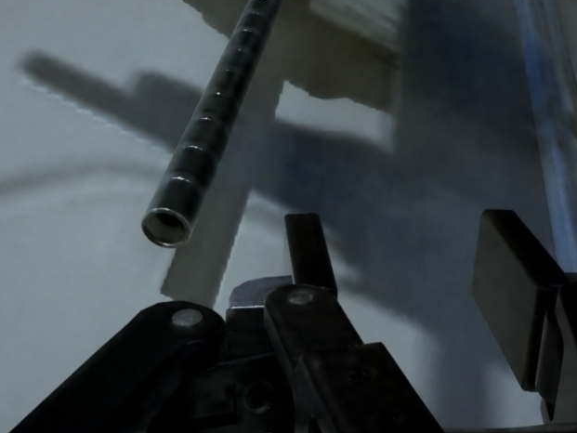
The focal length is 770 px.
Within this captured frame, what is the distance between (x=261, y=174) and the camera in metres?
0.450

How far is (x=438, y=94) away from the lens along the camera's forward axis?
629 mm

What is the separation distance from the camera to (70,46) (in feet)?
1.451

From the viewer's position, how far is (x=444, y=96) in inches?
24.91

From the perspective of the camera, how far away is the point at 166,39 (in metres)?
0.495

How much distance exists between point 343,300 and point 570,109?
40.8 cm

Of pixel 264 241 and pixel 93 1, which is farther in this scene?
pixel 93 1

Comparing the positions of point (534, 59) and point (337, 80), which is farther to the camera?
point (534, 59)

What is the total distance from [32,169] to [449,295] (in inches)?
9.70

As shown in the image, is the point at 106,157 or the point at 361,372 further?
the point at 106,157

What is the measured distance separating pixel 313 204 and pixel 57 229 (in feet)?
0.524

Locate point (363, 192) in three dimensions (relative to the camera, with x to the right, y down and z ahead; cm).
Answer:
(4.7, -1.5, 48.7)

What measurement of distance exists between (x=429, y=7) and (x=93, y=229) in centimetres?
49.2

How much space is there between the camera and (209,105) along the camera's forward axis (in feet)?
1.274

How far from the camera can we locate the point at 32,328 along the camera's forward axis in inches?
12.28

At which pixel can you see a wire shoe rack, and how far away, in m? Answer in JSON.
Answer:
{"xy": [163, 211], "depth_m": 0.322}

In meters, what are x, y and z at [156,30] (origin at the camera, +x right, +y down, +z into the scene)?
(-0.086, -0.121, 0.496)

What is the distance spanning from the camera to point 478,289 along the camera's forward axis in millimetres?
168
